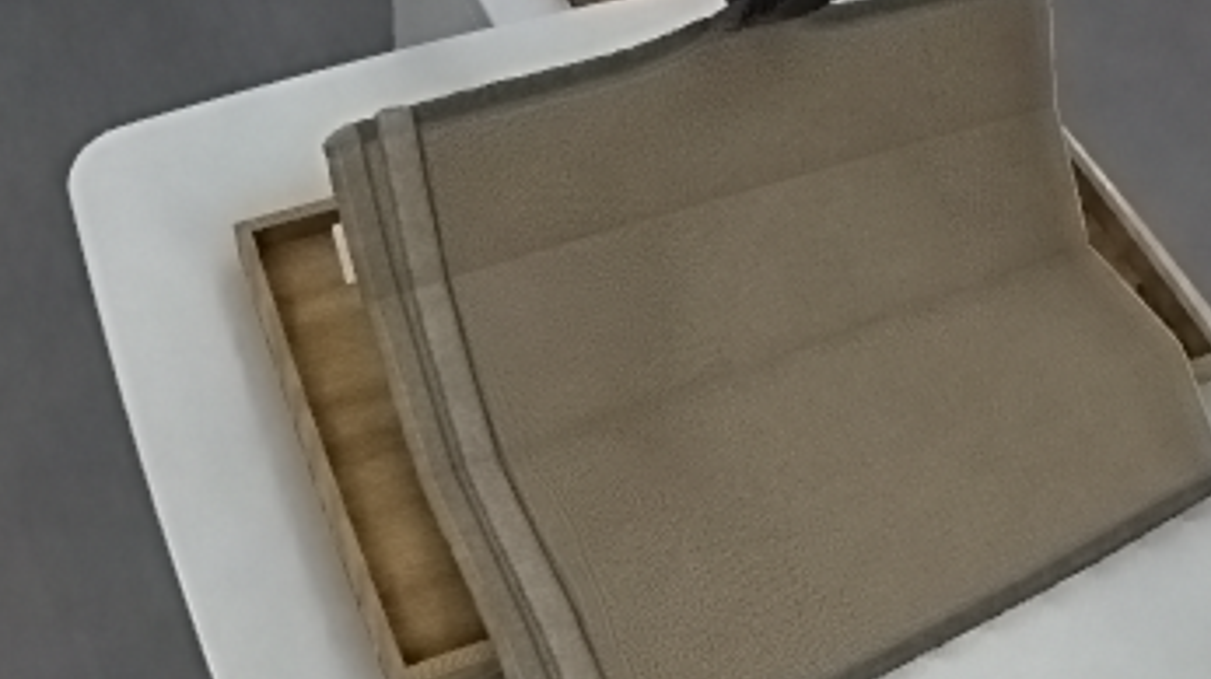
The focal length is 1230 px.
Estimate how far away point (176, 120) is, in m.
0.67
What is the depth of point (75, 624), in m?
1.26
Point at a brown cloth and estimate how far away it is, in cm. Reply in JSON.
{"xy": [733, 274], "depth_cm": 60.5}
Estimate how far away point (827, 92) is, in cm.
60.9
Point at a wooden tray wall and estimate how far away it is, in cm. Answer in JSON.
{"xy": [379, 642], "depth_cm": 49.5}
